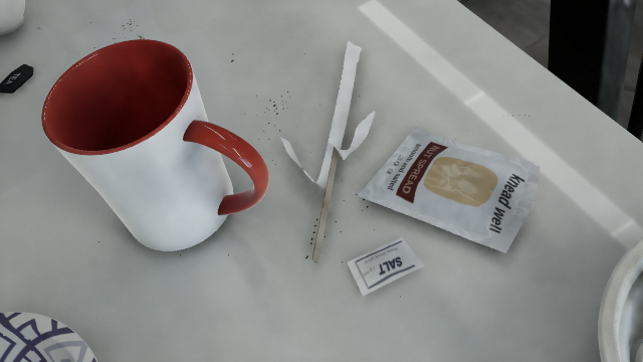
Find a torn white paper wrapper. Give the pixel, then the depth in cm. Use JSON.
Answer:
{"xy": [339, 131], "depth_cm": 49.8}

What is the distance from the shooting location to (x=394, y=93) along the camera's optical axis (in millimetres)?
528

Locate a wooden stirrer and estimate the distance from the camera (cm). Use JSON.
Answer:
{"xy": [323, 225], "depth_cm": 46.4}

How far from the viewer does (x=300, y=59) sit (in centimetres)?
56.8

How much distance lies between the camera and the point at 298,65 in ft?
1.853

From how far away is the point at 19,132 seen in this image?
0.581 metres

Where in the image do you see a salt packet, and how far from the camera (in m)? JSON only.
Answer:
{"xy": [383, 257], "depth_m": 0.444}

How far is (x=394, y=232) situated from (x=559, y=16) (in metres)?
0.622

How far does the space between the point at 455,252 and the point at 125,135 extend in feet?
0.734

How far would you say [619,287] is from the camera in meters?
0.346

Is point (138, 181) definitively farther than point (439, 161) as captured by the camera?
No

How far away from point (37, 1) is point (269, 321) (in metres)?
0.421

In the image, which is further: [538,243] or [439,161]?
[439,161]

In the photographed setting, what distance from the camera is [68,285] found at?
481 millimetres

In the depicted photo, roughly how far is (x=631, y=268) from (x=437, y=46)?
249 millimetres

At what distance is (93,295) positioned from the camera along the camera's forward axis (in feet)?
1.551

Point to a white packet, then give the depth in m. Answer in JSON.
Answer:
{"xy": [422, 184], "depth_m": 0.462}

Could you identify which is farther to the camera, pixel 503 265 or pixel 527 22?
pixel 527 22

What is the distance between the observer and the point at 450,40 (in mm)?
549

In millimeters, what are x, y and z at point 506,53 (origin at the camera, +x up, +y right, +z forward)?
(90, 132, 530)

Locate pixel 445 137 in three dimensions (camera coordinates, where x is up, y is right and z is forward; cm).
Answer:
(2.9, 8.2, 49.5)
